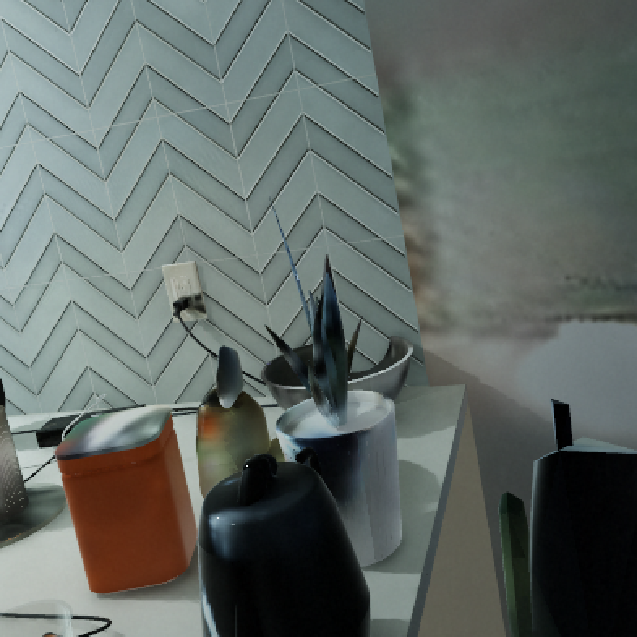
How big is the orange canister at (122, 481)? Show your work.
Real size: about 22.0 cm
Edges: (108, 413), (146, 586)
Apparent size = sqrt((146 - 108)^2 + (586 - 413)^2) = 177 px
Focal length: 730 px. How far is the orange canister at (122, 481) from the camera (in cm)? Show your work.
Distance = focal length * real size / apparent size = 730 * 22.0 / 177 = 90.7 cm
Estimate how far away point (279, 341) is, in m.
0.814
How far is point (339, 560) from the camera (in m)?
0.665
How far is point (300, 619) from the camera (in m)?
0.631
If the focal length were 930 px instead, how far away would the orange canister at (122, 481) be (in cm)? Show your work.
Distance = focal length * real size / apparent size = 930 * 22.0 / 177 = 115.6 cm
